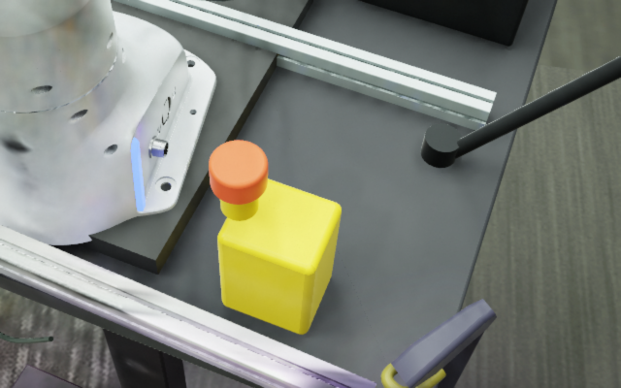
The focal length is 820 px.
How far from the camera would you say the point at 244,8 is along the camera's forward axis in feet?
2.570

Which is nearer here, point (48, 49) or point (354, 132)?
point (48, 49)

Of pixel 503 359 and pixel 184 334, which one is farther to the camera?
pixel 503 359

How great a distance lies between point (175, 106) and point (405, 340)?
26.8 cm

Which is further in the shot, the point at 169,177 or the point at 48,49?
the point at 169,177

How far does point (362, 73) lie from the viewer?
2.396 ft

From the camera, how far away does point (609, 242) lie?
1700 mm

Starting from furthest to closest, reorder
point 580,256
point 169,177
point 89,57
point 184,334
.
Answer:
point 580,256 > point 169,177 > point 184,334 > point 89,57

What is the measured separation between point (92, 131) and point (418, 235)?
272 mm

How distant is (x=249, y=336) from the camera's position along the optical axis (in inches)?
22.85

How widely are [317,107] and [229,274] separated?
0.223 m

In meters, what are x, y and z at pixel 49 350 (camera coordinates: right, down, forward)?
(-0.472, 0.284, 1.486)

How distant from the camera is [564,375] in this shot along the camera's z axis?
4.991 ft

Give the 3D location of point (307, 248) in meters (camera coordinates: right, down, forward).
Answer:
(-0.002, 0.036, 0.539)

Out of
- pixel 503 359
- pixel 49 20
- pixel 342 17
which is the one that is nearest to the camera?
pixel 49 20

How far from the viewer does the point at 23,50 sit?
479 mm

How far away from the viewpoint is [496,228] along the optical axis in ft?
5.587

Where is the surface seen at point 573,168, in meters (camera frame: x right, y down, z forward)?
(0.581, -0.057, 1.809)

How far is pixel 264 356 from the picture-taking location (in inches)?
22.92

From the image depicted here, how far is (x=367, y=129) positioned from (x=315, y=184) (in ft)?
0.252

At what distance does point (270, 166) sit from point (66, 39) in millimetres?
249

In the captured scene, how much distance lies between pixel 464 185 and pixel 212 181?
26.6 cm

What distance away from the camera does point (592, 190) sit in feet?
5.828
